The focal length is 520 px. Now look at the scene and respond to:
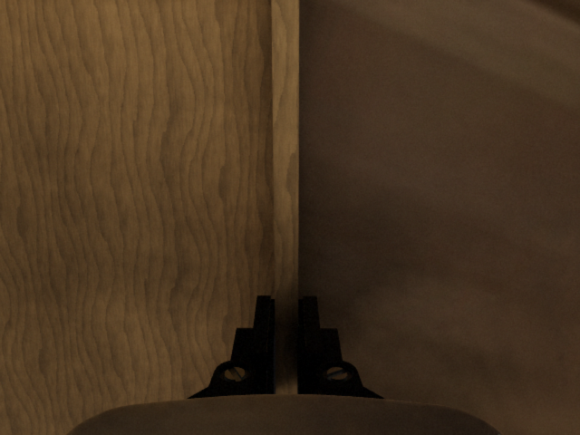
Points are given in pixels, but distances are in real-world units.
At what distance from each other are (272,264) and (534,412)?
151mm

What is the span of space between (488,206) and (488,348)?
69 mm

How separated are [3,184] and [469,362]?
0.213 m

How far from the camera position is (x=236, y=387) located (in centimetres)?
14.4

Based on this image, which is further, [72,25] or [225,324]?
[225,324]

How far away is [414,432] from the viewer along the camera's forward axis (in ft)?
0.357

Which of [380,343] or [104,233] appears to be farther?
[380,343]

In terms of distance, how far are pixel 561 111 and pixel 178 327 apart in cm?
17.8

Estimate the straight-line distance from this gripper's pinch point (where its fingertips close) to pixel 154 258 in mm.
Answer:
61

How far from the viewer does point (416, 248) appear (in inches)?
8.71

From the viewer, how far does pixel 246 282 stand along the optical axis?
212 mm

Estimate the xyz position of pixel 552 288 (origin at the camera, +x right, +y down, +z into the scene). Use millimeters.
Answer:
(115, 31, 227)

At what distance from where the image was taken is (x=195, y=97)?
188 mm

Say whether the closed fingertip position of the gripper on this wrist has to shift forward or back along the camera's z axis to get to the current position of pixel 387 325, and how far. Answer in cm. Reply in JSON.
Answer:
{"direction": "forward", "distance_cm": 3.5}

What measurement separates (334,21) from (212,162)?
2.74 inches

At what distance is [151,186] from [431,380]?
155 millimetres

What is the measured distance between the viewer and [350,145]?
8.14 inches

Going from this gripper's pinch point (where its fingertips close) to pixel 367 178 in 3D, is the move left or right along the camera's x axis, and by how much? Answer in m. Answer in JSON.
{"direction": "right", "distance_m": 0.033}

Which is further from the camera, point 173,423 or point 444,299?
point 444,299

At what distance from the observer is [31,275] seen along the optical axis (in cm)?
21.1

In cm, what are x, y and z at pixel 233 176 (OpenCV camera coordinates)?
(-2.2, -1.6, 19.8)

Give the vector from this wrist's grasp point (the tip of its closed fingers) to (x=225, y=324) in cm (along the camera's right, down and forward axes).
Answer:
(-2.6, 0.2, 2.0)

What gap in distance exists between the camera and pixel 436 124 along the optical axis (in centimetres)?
20.4

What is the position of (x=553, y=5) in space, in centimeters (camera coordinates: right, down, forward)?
(9.7, -7.8, 19.0)

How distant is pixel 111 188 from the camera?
0.655 ft

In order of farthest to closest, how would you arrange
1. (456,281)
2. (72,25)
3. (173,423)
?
(456,281)
(72,25)
(173,423)

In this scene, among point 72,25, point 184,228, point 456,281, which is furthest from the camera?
point 456,281
